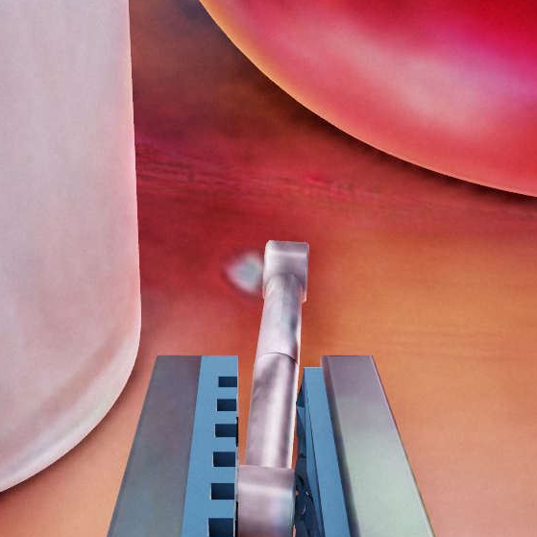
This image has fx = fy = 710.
> What's the planar correction from the current tool axis to the metal rod near (280, 279) (mm)?
3 mm right, 4 mm up
> How far in front of the end effector tip, along its axis, is the metal rod near (280, 279) (mm)?
35 mm
